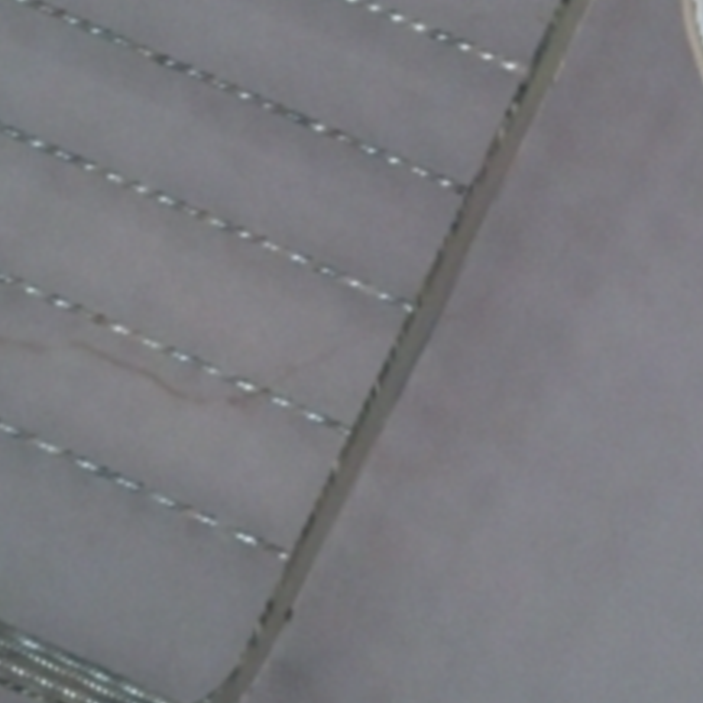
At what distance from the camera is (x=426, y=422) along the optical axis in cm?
89.9

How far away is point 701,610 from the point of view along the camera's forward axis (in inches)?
34.70

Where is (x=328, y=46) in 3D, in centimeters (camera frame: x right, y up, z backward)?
(-0.5, 7.0, -92.3)

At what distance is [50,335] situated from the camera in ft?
3.003

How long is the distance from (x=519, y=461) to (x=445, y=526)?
2.2 centimetres

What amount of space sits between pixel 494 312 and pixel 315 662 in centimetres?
8.8

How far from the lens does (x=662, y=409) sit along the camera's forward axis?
89.3cm

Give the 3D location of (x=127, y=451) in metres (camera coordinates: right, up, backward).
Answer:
(-0.050, -0.023, -0.906)

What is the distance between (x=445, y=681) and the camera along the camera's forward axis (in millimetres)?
885

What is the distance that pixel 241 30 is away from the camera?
92.7 cm

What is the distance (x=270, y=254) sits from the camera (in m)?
0.913

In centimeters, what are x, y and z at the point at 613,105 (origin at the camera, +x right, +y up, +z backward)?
(6.0, 5.6, -91.1)

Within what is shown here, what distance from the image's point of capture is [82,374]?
0.912 meters

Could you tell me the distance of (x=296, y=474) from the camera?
0.900 metres
